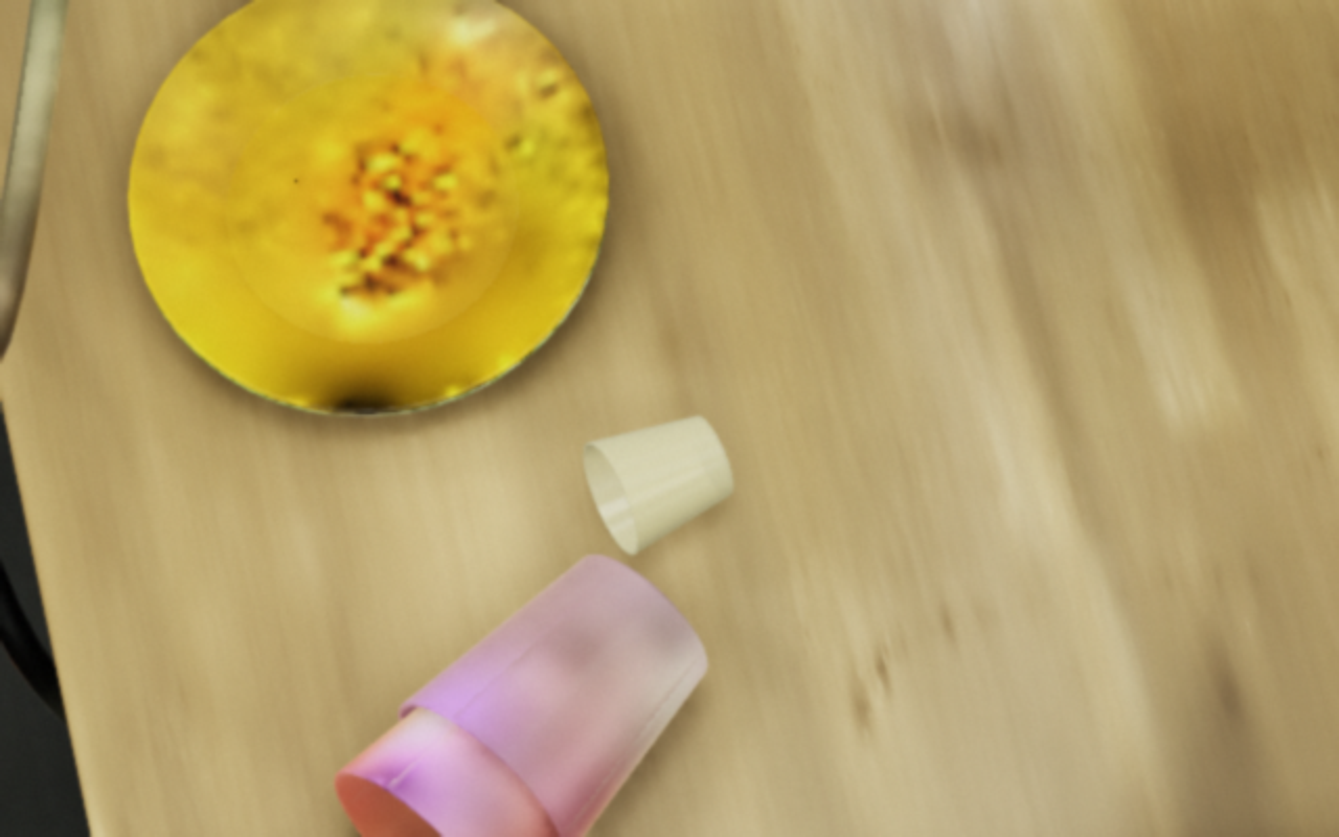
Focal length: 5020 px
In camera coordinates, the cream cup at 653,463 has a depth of 1.71 m.
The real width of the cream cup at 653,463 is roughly 0.04 m.
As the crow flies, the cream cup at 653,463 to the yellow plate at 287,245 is 0.17 m.
